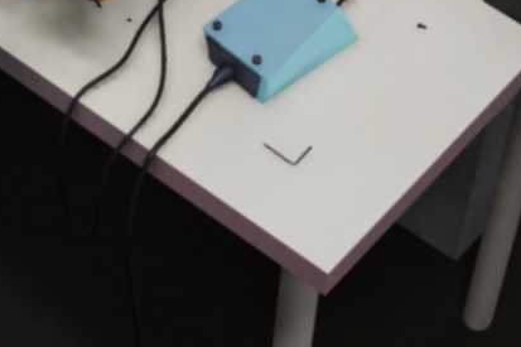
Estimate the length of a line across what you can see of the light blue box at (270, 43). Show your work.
Physical span: about 10.2 cm
Edges: (238, 0), (298, 80)
Span in the image = sqrt((298 - 238)^2 + (80 - 0)^2) = 100 px
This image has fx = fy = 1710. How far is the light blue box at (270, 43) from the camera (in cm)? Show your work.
Distance from the camera = focal length * physical span / span in the image = 1710 * 10.2 / 100 = 174.4 cm
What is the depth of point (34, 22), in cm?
176.9
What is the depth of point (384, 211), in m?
1.594
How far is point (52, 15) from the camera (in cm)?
177.6
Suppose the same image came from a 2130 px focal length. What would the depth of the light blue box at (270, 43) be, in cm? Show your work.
Distance from the camera = focal length * physical span / span in the image = 2130 * 10.2 / 100 = 217.3 cm
